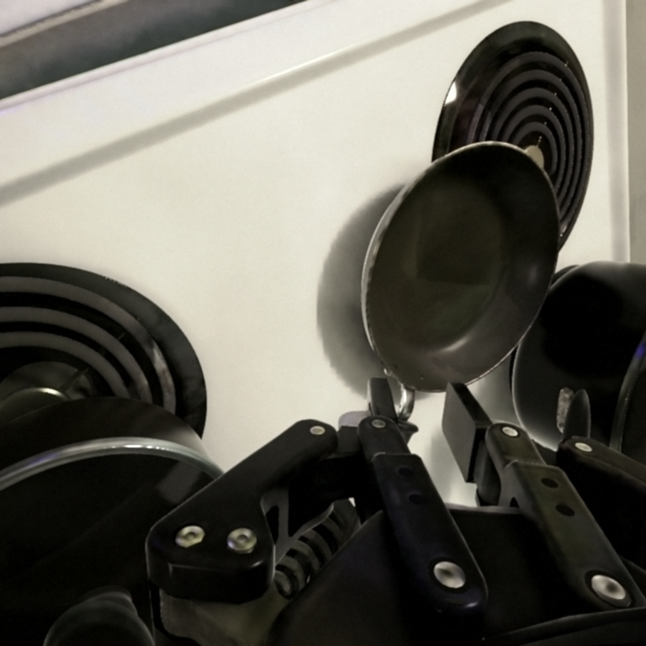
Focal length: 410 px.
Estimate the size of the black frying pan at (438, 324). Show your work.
Real span ~ 19.8 cm
Edge pixels: (371, 345), (553, 186)
Span in the image = sqrt((553 - 371)**2 + (345 - 186)**2) = 242 px
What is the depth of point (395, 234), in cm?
32.1
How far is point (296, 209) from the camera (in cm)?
28.5
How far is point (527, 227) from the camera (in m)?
0.368
